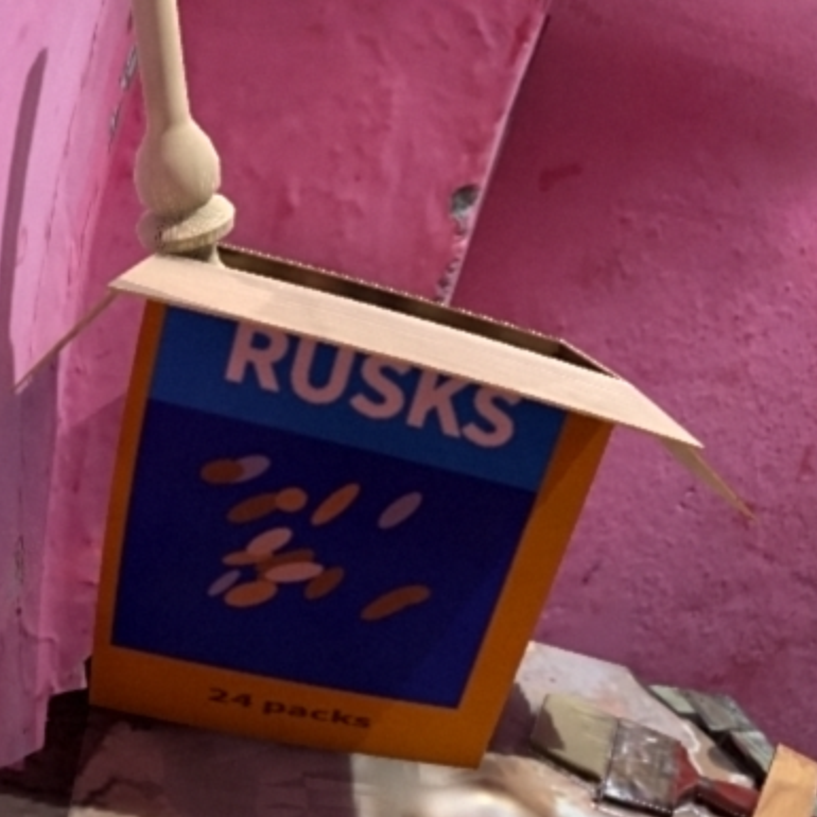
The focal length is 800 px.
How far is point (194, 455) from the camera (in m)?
0.331
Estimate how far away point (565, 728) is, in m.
0.491
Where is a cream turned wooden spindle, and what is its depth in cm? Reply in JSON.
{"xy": [179, 230], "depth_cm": 28.1}
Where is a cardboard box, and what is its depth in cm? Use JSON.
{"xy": [283, 529], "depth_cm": 35.5}
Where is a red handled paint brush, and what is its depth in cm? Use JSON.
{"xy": [616, 750], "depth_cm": 48.2}
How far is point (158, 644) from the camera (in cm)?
36.4
